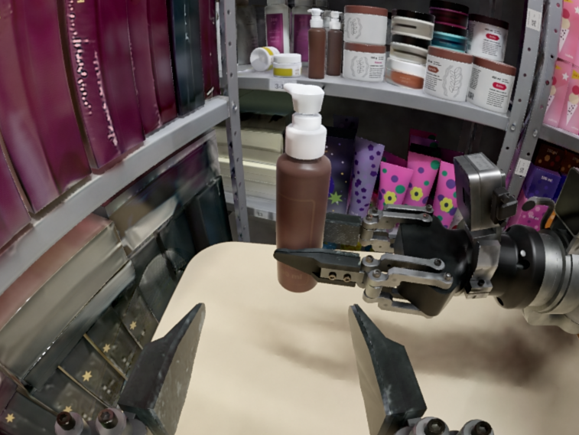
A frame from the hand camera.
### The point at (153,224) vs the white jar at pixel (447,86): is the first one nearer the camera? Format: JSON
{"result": true}

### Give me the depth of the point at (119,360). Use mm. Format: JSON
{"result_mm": 366}

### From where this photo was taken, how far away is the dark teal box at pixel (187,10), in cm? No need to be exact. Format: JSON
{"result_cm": 32}

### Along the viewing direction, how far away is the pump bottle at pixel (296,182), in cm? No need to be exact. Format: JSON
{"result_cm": 17}

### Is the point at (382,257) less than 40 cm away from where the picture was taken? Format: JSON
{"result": true}

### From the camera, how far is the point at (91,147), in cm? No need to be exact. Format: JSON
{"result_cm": 24}

